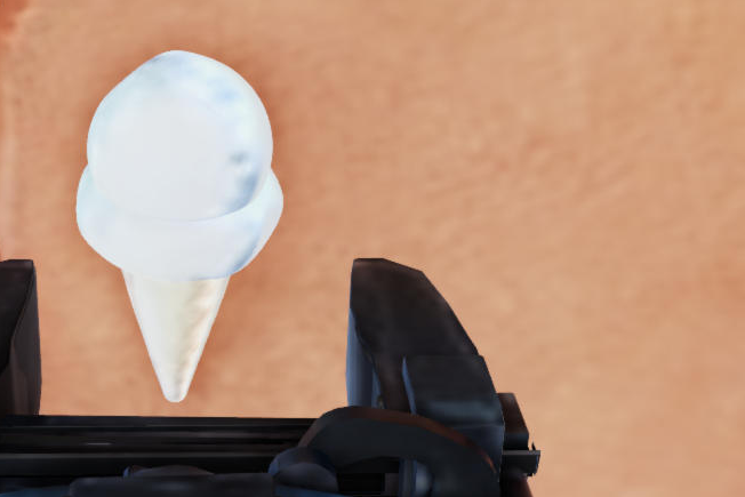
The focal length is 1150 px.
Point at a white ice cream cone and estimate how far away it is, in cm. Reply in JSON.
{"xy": [186, 167], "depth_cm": 21.8}
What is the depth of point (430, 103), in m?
0.256
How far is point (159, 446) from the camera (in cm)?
16.2
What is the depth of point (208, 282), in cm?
24.3
